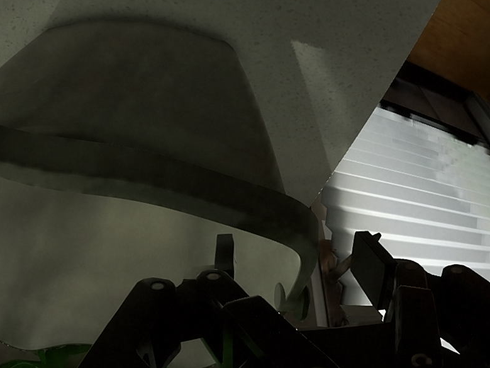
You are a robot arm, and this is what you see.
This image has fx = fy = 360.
Question: How far should the hand move laterally to line up with the bin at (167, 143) in cm? A rough figure will do.
Answer: Left: 6 cm.

Question: the spot at (169, 40) relative to the jaws, all three axes please
Use cm. A rough figure will do.
Answer: Left: 7 cm, up: 11 cm, forward: 12 cm.

Question: What is the distance that the fingertips are from the spot at (111, 46) in cm? A rough figure will do.
Answer: 17 cm.

Question: How far ahead of your fingertips is the spot at (236, 233), counting only the way the gripper faces in cm? A rough figure will do.
Answer: 11 cm.

Question: How far do the fingertips need to slide left or right to match up with the spot at (236, 233) in cm? A rough figure will do.
Answer: Left: 2 cm.

Question: Along the gripper's pointing direction, would the bin lie beyond a 2.9 cm advance?
Answer: No.

Question: In the wrist camera image, does the gripper need to move up or down to point straight at the bin?
Answer: Up.

